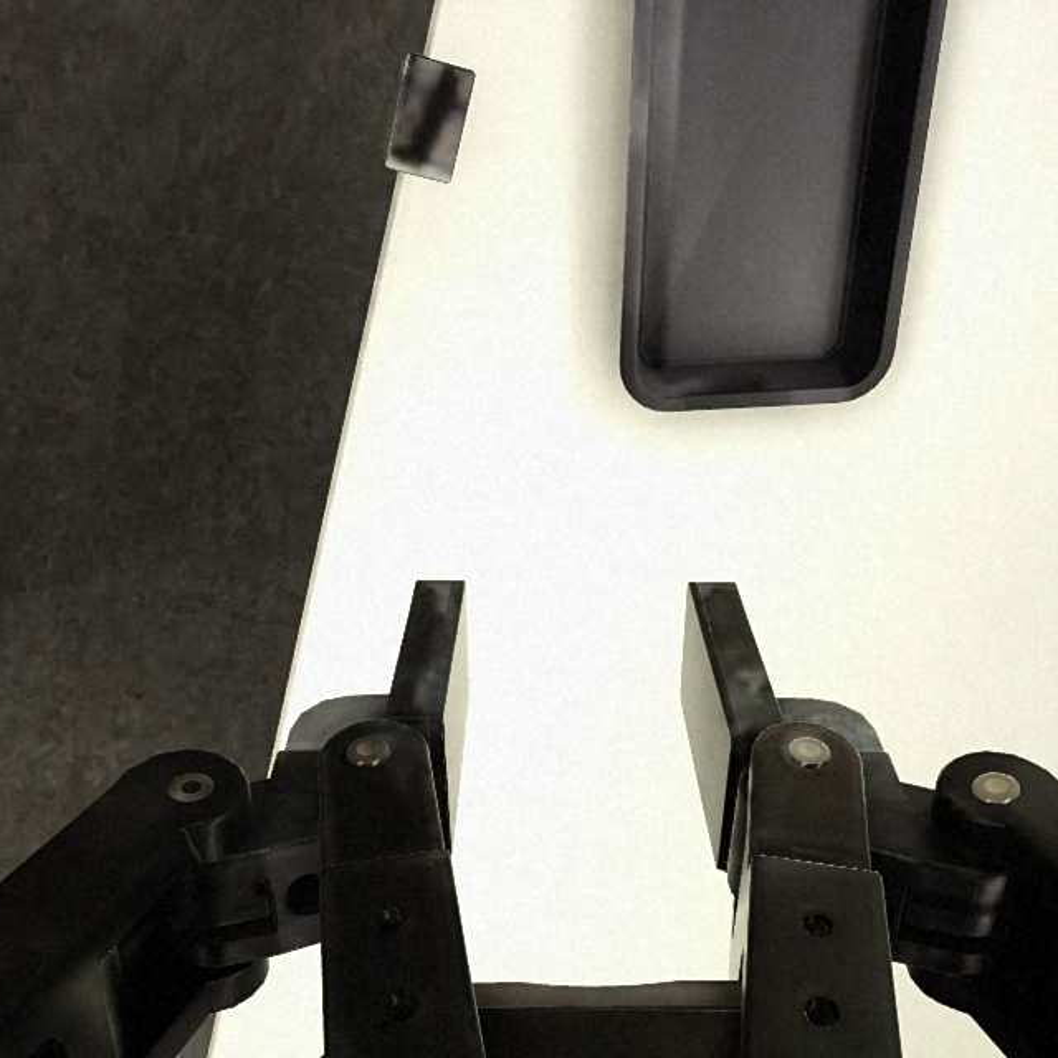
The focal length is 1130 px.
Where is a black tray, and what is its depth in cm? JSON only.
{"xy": [832, 166], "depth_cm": 46.5}
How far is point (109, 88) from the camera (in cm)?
111.1
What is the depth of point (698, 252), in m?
0.471
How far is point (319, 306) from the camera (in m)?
1.237
